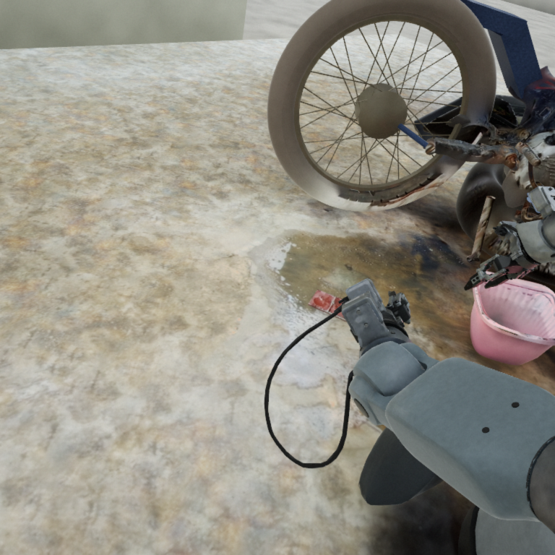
Point (464, 535) has a depth from the camera of 68.3 centimeters.
Point (433, 363) has a depth from the camera of 53.2 centimeters.
Point (521, 413) has a depth from the camera of 37.0 centimeters.
Point (524, 298) has a depth from the camera of 117.5 centimeters.
Point (533, 311) has a depth from the camera of 116.8 centimeters.
